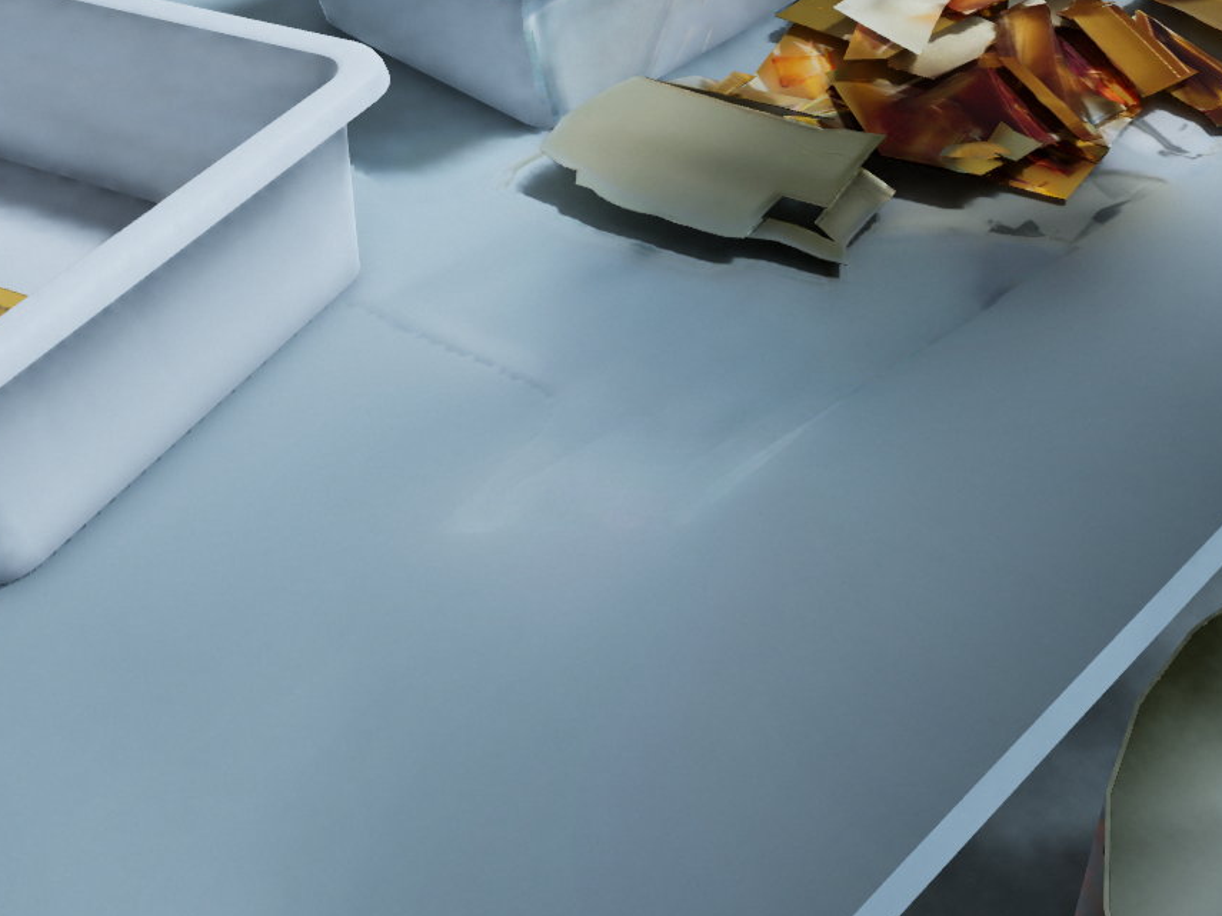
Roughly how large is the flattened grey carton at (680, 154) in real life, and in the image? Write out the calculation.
Physical size ≈ 15.4 cm
Edges: (555, 126), (885, 202)
Size in the image = sqrt((885 - 555)^2 + (202 - 126)^2) = 339 px
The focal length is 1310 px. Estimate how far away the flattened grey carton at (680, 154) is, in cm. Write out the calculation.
Depth = focal length * physical size / size in the image = 1310 * 15.4 / 339 = 59.5 cm
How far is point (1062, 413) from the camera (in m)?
0.481
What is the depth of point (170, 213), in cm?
42.0
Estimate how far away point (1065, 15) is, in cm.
69.4
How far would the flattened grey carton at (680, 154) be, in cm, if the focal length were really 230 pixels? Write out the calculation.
Depth = focal length * physical size / size in the image = 230 * 15.4 / 339 = 10.4 cm
